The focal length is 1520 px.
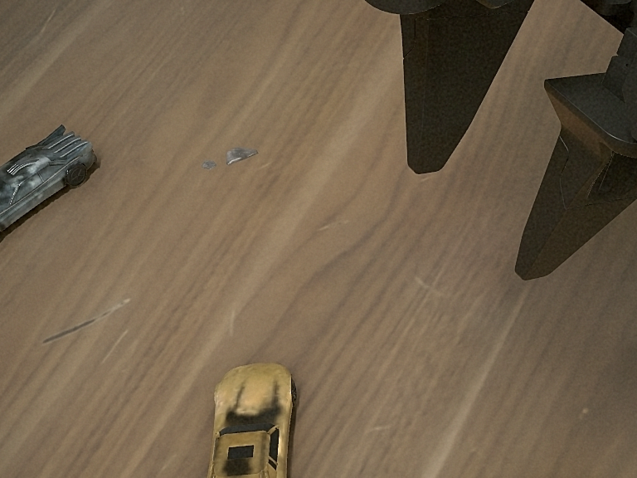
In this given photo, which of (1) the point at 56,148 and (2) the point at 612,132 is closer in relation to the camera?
(2) the point at 612,132

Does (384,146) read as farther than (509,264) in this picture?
Yes

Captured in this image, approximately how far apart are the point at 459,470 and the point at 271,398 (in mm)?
73

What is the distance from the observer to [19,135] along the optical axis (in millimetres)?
713

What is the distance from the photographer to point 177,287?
0.62 m

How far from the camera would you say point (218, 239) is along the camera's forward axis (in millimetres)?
634

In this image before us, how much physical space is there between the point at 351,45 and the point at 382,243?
0.454 ft

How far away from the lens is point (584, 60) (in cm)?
67.3

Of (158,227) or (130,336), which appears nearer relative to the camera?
(130,336)

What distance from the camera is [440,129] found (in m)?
0.44

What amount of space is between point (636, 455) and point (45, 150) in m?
0.30

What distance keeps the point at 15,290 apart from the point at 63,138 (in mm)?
83

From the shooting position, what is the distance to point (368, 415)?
54.9 centimetres

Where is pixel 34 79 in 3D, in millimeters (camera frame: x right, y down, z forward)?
(-138, -78, 745)

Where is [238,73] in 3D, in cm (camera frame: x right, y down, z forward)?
(-3.8, -7.8, 71.6)

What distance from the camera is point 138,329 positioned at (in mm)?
605

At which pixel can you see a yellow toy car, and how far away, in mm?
[246, 407], 546 mm

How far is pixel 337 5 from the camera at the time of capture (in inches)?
29.17
